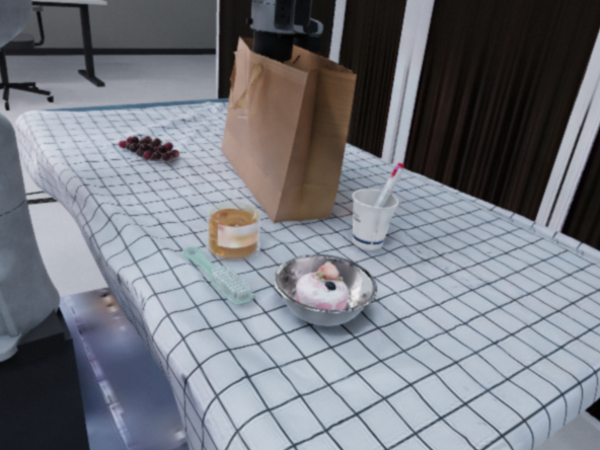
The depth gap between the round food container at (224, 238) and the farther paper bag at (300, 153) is 12.2 cm.
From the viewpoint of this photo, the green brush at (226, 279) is 66.8 cm away.
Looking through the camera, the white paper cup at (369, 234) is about 79.3 cm away.
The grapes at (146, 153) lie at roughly 108.0 cm from the camera.
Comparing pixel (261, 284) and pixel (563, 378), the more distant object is pixel (261, 284).
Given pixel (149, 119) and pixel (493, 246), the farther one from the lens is pixel (149, 119).
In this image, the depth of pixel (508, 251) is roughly 84.9 cm.
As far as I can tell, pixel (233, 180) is 102.8 cm from the camera.
